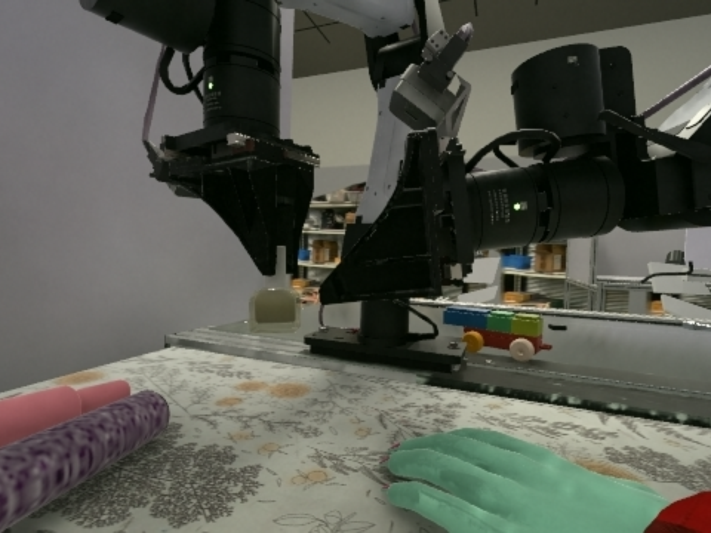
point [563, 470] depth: 169 mm.
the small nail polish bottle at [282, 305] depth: 265 mm.
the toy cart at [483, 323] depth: 486 mm.
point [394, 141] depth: 436 mm.
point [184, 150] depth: 291 mm.
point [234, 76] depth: 264 mm.
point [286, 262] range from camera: 280 mm.
